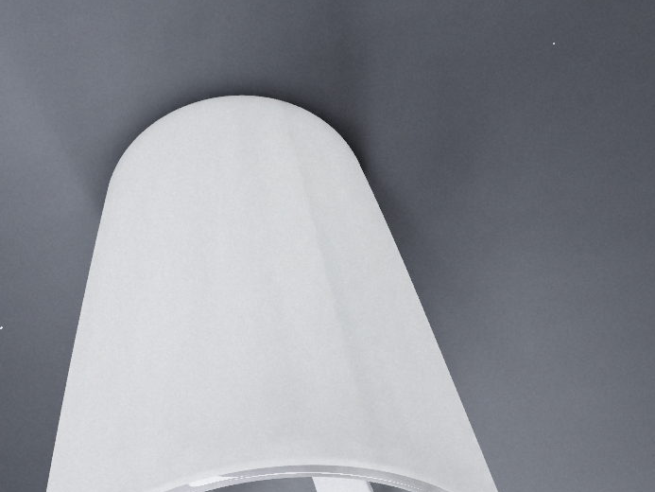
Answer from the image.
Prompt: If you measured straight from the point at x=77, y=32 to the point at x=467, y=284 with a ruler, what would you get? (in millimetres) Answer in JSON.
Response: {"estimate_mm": 130}

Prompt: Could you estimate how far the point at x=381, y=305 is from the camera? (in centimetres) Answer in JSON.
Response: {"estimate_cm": 19.5}

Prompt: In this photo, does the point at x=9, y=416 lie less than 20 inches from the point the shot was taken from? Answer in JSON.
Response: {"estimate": true}

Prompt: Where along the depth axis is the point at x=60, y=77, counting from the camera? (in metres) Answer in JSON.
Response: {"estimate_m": 0.249}

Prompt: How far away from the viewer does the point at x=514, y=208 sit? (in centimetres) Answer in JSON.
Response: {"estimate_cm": 29.0}

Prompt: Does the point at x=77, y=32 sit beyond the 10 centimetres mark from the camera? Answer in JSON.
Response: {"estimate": true}

